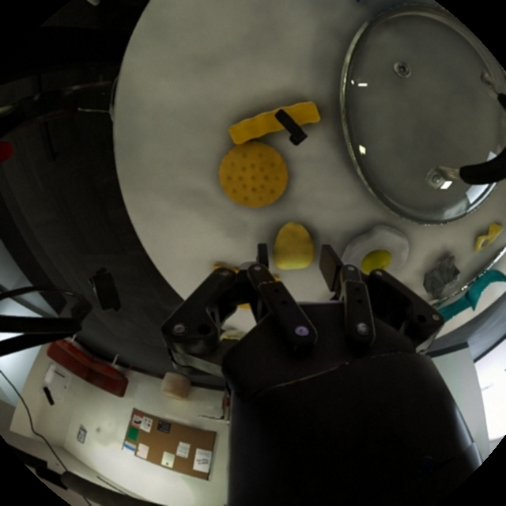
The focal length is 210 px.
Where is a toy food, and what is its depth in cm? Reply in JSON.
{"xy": [295, 242], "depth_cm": 16.6}
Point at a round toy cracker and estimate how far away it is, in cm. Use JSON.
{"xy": [265, 183], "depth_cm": 13.9}
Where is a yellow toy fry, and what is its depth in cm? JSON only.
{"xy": [243, 128], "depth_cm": 11.0}
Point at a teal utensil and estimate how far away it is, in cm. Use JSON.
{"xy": [468, 299], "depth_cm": 17.8}
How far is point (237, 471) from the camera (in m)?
0.032
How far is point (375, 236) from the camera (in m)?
0.152
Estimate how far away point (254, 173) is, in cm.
13.6
